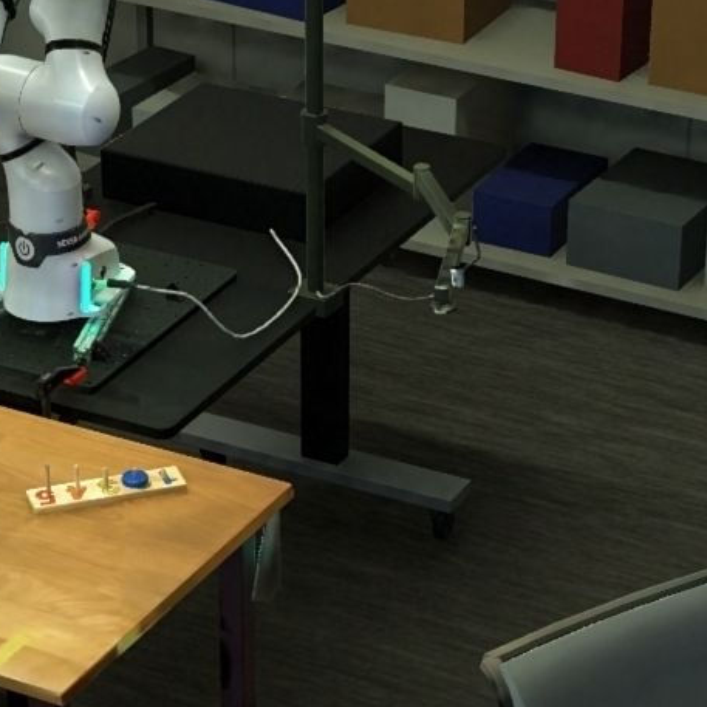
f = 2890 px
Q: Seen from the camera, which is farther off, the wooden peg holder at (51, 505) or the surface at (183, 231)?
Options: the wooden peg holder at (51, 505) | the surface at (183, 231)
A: the surface at (183, 231)
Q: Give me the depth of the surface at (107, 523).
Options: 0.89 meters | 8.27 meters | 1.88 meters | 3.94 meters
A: 3.94 meters
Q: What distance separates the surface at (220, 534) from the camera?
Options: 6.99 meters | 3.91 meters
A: 3.91 meters
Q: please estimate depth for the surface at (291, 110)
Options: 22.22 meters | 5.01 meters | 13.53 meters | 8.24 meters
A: 5.01 meters
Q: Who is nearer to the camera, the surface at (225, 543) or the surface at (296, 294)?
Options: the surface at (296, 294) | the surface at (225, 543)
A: the surface at (225, 543)
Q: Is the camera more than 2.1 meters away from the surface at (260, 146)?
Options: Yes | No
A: Yes
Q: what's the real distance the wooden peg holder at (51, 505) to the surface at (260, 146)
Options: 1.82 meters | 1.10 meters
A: 1.10 meters
